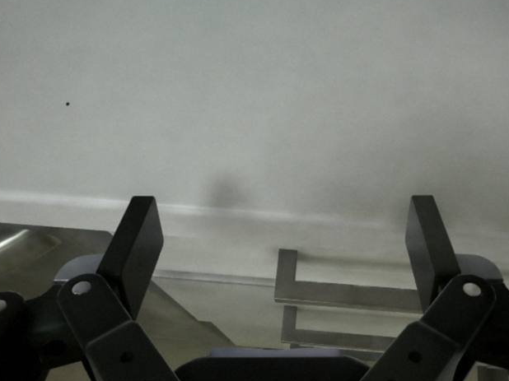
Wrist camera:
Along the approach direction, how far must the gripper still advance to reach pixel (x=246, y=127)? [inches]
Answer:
2.2 inches
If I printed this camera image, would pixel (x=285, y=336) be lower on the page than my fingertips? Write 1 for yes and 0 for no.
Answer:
1
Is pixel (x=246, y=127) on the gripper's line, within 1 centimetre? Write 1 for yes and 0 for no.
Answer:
0
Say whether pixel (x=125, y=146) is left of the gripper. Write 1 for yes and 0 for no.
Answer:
1
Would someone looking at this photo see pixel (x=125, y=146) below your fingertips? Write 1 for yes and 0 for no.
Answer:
0
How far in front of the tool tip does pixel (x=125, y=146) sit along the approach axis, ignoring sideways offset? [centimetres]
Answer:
4.8 centimetres
